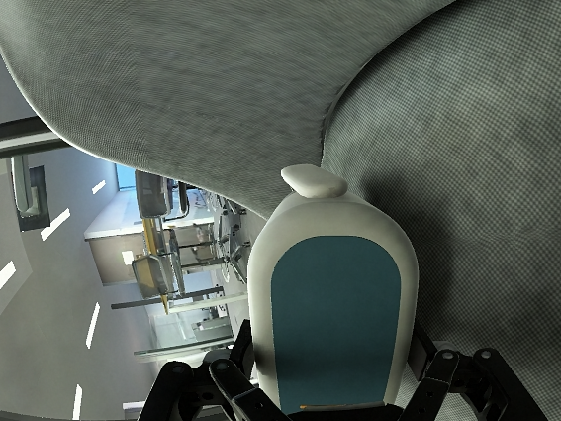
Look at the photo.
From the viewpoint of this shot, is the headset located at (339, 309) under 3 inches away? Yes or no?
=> no
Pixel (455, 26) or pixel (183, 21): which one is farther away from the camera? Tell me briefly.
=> Pixel (183, 21), it's more distant.
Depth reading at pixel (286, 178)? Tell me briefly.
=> Maybe 6.9 inches.
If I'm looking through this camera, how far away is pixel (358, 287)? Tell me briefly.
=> About 4.2 inches.
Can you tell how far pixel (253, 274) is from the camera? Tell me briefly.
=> It's about 4.6 inches away.
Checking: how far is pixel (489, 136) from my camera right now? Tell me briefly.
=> Looks like 4.1 inches.
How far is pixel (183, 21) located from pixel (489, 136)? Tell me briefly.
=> Around 7.9 inches, point to point.
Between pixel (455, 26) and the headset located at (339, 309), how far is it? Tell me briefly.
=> My estimate is 6.9 inches.
